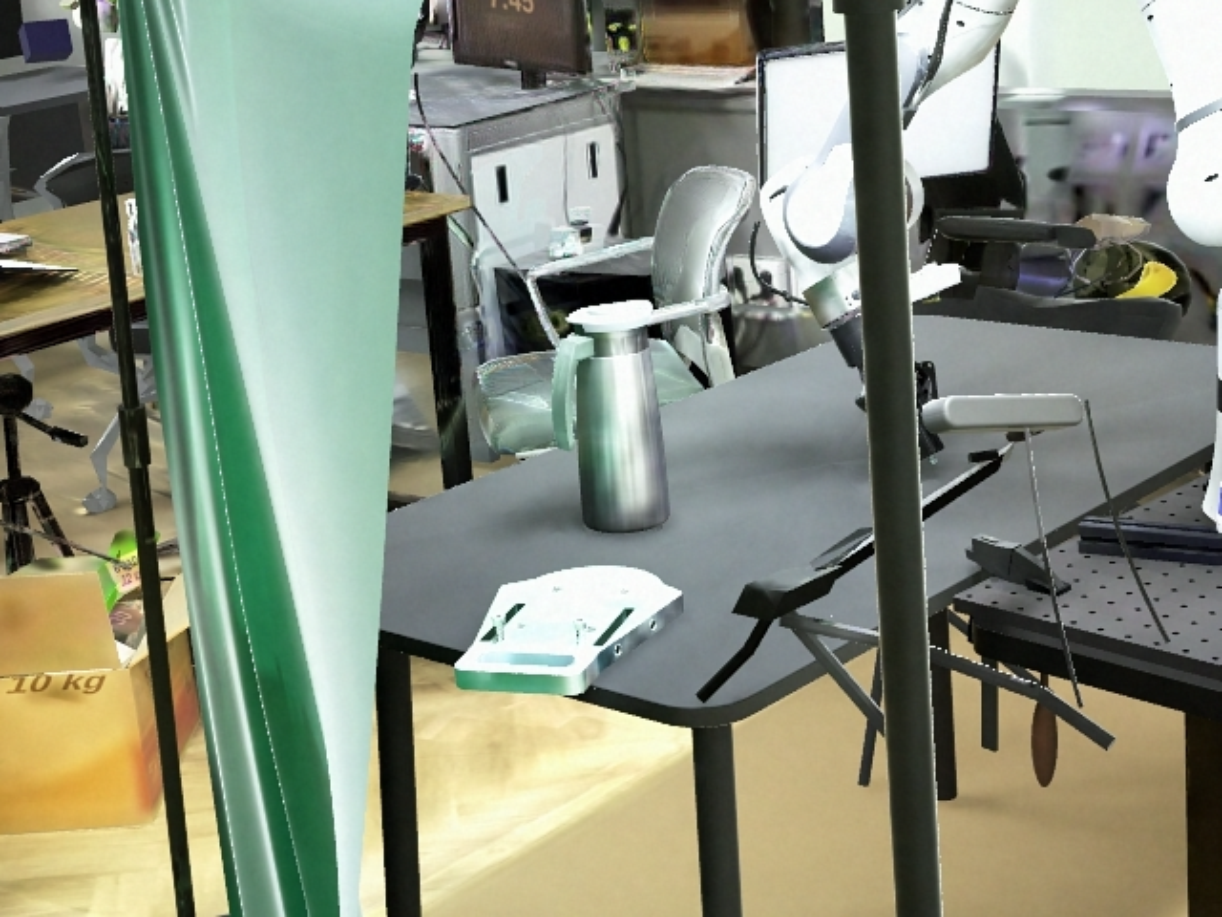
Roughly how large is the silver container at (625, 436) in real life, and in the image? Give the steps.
True size: about 21.9 cm
Edge pixels: (594, 332), (622, 532)
Apparent size = sqrt((622 - 594)^2 + (532 - 332)^2) = 202 px
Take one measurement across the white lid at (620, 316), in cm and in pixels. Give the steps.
True size: about 8.8 cm
Edge pixels: (571, 323), (652, 312)
Apparent size = sqrt((652 - 571)^2 + (323 - 312)^2) = 82 px
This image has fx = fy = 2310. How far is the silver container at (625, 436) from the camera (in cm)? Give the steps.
Distance = focal length * true size / apparent size = 2310 * 21.9 / 202 = 250.4 cm
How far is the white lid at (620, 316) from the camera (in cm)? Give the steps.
Distance = focal length * true size / apparent size = 2310 * 8.8 / 82 = 247.9 cm
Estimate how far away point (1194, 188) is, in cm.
211.5
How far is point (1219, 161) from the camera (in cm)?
210.3
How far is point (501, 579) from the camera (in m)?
2.368
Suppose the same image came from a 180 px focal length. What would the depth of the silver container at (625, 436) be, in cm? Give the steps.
Distance = focal length * true size / apparent size = 180 * 21.9 / 202 = 19.5 cm
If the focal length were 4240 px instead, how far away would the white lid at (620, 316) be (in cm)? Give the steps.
Distance = focal length * true size / apparent size = 4240 * 8.8 / 82 = 455.0 cm
